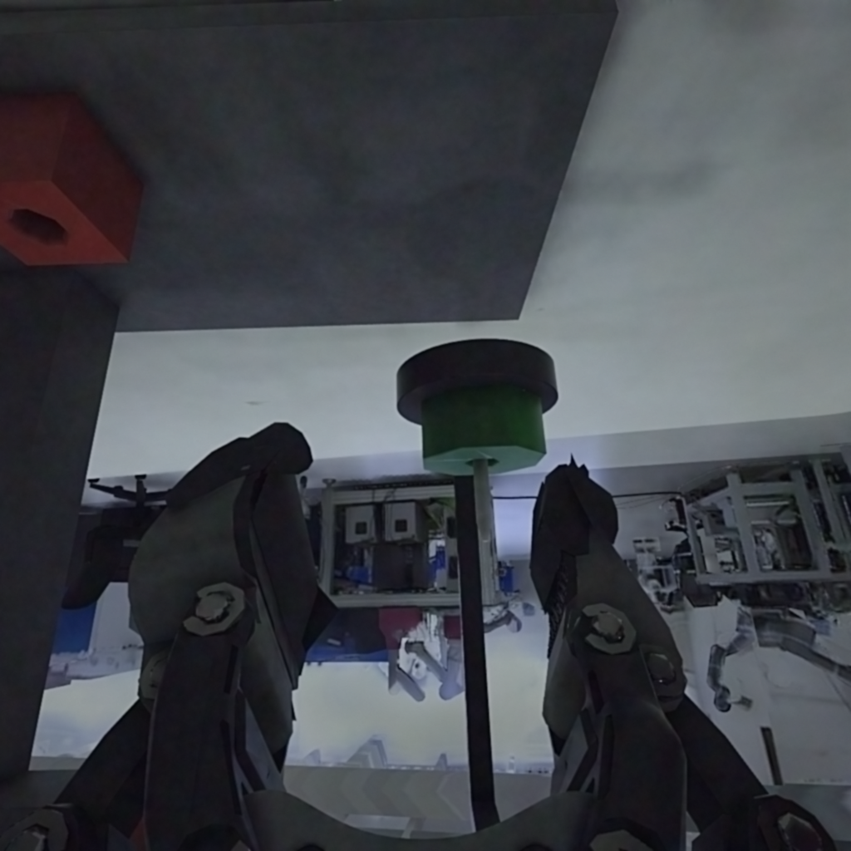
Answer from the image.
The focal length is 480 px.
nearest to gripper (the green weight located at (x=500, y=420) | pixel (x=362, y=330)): The green weight located at (x=500, y=420)
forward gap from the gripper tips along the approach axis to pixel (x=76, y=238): 1.9 inches
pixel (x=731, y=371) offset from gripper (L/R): 8.7 inches right
